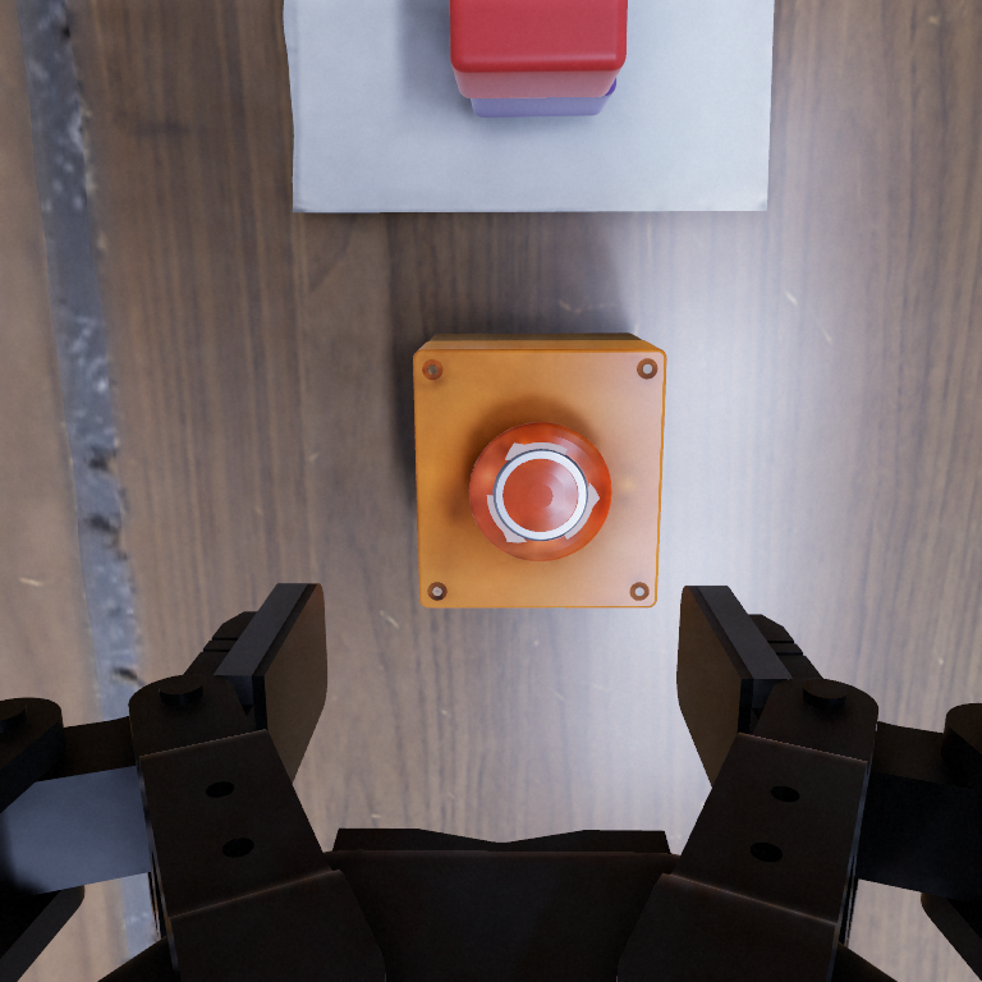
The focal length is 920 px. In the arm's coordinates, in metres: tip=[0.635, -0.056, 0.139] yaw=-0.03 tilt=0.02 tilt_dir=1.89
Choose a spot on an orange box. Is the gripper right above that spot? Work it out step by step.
Orange box: at (504, 411)
Where the gripper would land: (503, 496)
Offset right in the picture: about -0.001 m
Offset up in the picture: about 0.021 m
Picture right, in the arm's axes = (cos(yaw), sin(yaw)) = (cos(-0.03), sin(-0.03)) = (1.000, -0.030)
Picture up, in the arm's axes = (-sin(yaw), cos(yaw)) = (0.030, 1.000)
Move = offset right * picture right + offset up * picture up = -0.001 * (1.000, -0.030) + 0.021 * (0.030, 1.000) = (0.000, 0.021) m
Target = tip + move = (0.635, -0.056) + (0.000, 0.021) = (0.635, -0.035) m
Length of the move = sqrt(0.000^2 + 0.021^2) = 0.021 m
Lined up (within 0.02 m)? 0.021 >= 0.02, so no
